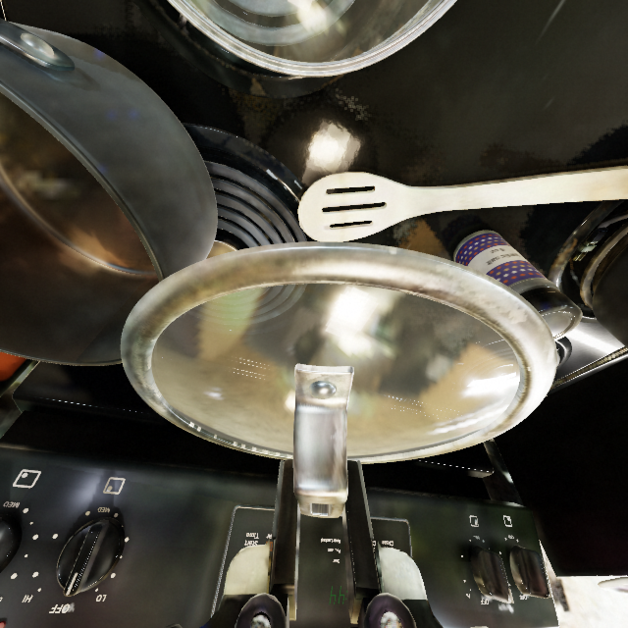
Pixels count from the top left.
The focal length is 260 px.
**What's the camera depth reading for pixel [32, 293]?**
~20.3 centimeters

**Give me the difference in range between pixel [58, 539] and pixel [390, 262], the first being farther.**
~16.3 centimeters

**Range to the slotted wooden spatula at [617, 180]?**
~20.9 centimeters

